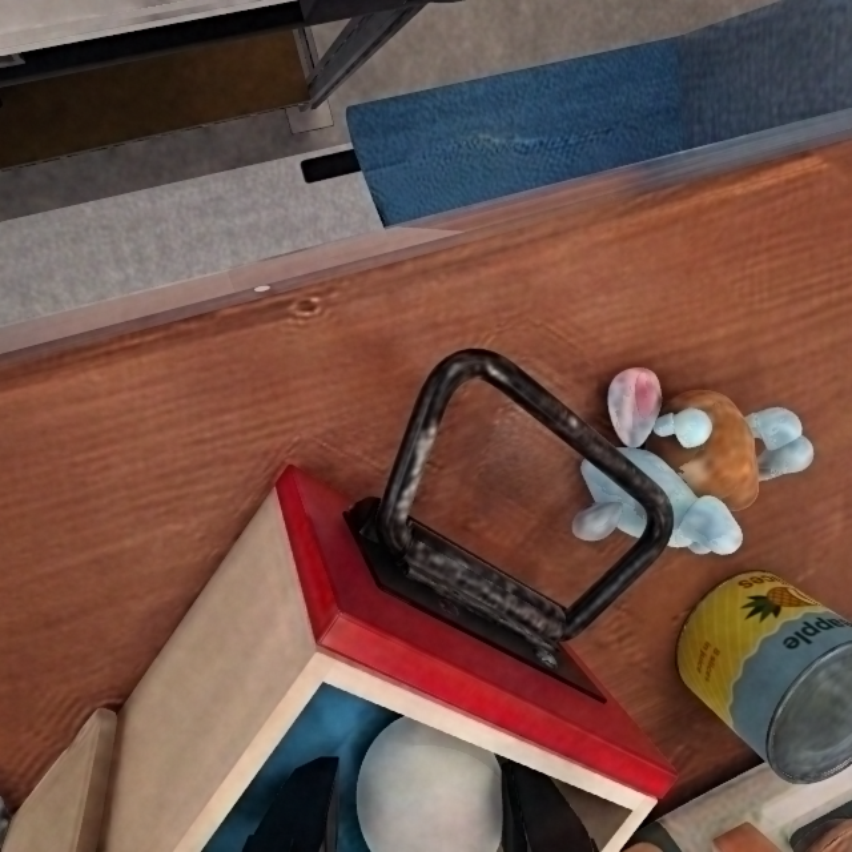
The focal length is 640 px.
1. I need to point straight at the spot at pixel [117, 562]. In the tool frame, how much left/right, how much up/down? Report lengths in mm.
left: 91 and up: 63
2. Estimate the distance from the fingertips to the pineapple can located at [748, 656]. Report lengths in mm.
143
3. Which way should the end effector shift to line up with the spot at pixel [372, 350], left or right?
left
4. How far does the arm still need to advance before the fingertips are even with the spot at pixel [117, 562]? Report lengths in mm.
13
